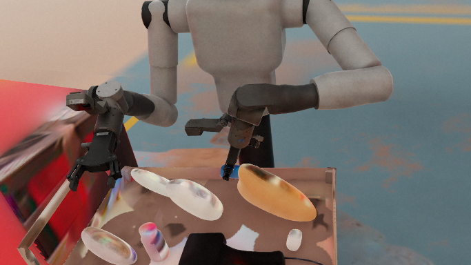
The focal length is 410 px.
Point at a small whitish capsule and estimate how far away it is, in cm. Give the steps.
Location: (292, 235)
Endpoints: (291, 250), (297, 229)
Size in pixels = √((297 - 291)² + (250 - 229)²) = 22 px
Physical size ≈ 5.1 cm
Distance = focal length × physical size / size in pixels = 410 × 5.1 / 22 = 95.0 cm
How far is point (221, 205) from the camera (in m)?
1.035
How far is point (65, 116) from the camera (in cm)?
114.5
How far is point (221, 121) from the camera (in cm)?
97.7
